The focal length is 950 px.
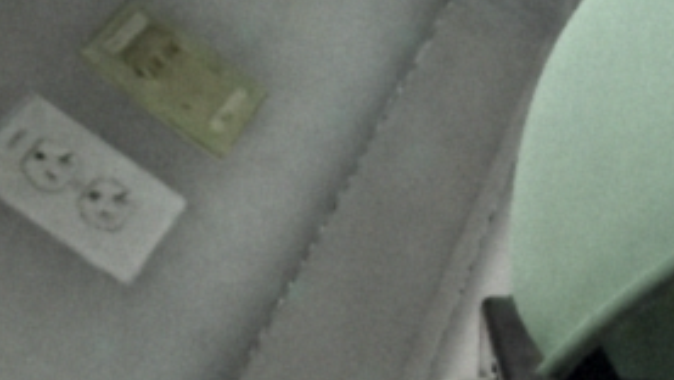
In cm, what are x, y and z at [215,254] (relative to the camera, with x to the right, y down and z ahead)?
(-7.4, 3.9, 59.1)

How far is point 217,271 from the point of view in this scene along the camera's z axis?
0.587 metres

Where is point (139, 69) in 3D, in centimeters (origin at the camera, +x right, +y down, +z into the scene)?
(-12.6, -7.7, 61.0)

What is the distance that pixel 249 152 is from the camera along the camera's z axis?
635mm

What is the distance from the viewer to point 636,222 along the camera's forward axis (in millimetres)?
124

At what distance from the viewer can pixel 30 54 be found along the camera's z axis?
58.7 centimetres

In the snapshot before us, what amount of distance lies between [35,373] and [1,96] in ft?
0.543

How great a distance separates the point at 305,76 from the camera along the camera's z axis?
686 millimetres

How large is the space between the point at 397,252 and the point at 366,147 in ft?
0.259

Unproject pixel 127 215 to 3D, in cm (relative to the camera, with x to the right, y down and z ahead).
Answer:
(-12.3, 1.4, 56.8)

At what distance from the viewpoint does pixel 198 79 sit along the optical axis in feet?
2.077

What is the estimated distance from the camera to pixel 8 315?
0.517m

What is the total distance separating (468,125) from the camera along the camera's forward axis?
0.719 metres

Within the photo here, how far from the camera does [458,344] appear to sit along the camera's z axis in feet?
1.900
